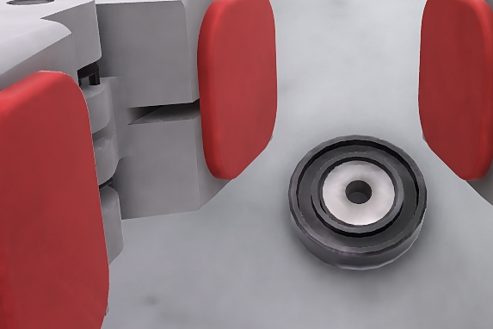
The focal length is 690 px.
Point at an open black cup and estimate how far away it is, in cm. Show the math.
Location: (363, 243)
Endpoints: (289, 202), (426, 202)
Apparent size = 426 − 289 = 137 px
True size ≈ 3.3 cm
Distance = focal length × true size / apparent size = 690 × 3.3 / 137 = 16.6 cm
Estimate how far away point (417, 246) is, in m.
0.168
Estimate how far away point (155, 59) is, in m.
0.102
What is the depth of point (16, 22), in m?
0.076
